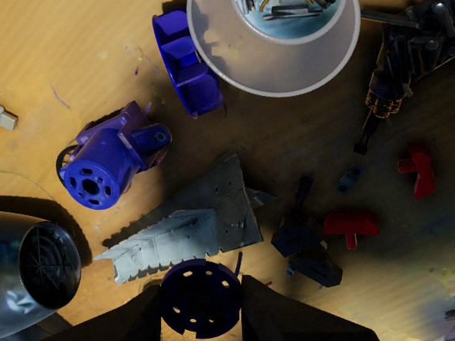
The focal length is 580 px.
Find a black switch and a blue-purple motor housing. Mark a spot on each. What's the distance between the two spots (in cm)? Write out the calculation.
Black switch: at (322, 273), depth ~ 30.8 cm
Blue-purple motor housing: at (110, 149), depth ~ 27.6 cm
Offset in the image plane ~ 12.7 cm
Depth offset = 30.8 - 27.6 = 3.2 cm
Distance = sqrt(offset in the image plane**2 + depth offset**2) = sqrt(12.7**2 + 3.2**2) = 13.1 cm
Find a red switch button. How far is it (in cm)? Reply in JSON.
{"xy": [423, 158], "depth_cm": 25.5}
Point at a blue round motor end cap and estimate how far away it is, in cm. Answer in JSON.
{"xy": [218, 300], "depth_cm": 18.4}
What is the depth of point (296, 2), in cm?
24.3
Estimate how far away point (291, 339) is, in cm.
11.1
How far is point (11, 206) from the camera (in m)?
0.369
